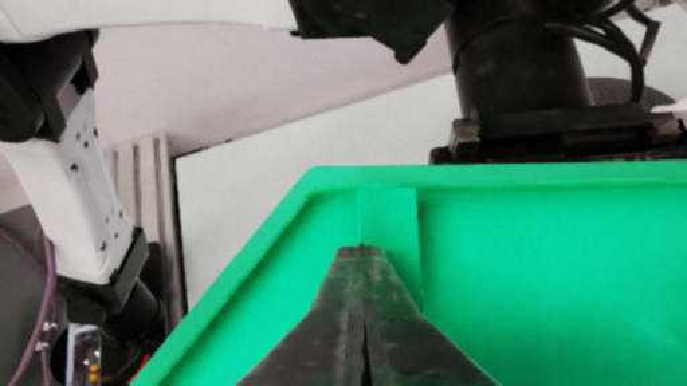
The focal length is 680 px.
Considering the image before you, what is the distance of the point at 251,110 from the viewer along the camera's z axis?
3.163 ft

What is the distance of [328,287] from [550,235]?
0.070m

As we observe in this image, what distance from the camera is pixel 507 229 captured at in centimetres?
16.3

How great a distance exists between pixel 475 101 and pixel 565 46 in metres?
0.046

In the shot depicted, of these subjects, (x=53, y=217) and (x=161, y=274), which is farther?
(x=161, y=274)

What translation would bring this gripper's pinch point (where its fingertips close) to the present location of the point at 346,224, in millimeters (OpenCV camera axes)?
(-3, -1, 25)

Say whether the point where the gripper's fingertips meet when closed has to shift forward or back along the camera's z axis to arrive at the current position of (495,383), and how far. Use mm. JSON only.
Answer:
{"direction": "back", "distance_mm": 60}

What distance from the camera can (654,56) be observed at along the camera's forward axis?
85.1 centimetres

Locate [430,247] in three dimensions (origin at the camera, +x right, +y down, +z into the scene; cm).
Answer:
(2.1, 1.3, 16.2)

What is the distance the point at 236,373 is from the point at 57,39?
34.5 centimetres

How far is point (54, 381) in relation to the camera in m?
0.728

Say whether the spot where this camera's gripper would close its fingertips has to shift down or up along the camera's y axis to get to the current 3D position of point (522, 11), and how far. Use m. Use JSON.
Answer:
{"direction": "up", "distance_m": 0.089}

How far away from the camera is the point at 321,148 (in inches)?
34.32

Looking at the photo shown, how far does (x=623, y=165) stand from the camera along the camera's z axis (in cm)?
16.1

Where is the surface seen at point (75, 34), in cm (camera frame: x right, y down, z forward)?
(-17.3, -10.3, 44.1)

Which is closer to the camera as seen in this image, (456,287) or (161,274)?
(456,287)

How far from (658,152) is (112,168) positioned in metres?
0.800

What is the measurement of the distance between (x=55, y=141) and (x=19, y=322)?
0.435 meters

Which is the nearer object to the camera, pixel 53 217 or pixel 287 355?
pixel 287 355

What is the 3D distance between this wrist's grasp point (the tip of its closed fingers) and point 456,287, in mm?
32

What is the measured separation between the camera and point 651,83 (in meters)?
0.823

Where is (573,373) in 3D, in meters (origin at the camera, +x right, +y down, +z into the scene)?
(0.050, 0.039, 0.148)

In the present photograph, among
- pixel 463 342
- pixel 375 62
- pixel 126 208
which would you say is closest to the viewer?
pixel 463 342

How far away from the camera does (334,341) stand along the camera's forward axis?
0.092 meters

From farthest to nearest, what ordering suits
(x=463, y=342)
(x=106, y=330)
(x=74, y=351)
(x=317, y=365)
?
(x=74, y=351)
(x=106, y=330)
(x=463, y=342)
(x=317, y=365)

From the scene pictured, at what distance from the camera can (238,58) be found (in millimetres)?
898

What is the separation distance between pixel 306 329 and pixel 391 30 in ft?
0.760
